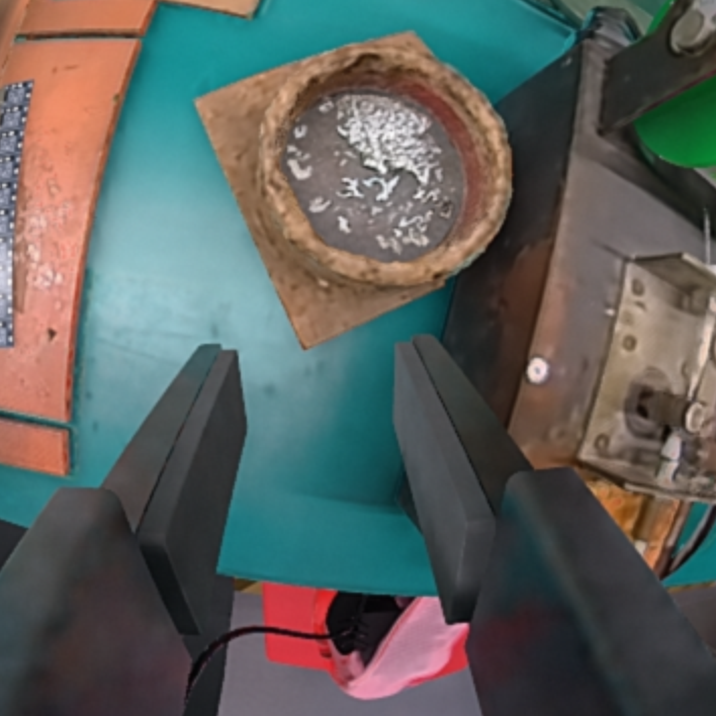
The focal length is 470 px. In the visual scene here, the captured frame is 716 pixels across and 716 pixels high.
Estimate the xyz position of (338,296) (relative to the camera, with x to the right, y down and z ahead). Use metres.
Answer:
(-0.007, -0.023, 0.173)

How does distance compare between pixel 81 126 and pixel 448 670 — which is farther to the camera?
pixel 448 670

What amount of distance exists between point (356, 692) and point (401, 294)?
1.485 ft

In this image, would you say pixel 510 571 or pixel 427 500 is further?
pixel 427 500

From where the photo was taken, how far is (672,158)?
0.305 ft

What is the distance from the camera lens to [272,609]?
492mm

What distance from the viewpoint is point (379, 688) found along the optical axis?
0.417 metres

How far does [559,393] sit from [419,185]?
0.318 ft

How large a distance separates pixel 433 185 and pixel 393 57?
53mm

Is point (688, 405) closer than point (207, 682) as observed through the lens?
Yes

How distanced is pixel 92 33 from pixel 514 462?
0.215 metres

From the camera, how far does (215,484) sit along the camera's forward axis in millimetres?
61

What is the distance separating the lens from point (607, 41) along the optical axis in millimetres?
131

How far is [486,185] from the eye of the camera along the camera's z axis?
0.495ft

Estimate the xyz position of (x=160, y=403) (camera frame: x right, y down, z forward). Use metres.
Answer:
(-0.028, 0.006, 0.062)

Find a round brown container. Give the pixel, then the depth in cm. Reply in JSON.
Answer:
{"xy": [336, 290], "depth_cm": 17.3}

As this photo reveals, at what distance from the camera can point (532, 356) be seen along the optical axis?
0.395 ft

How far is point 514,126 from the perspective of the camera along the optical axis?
0.503 ft
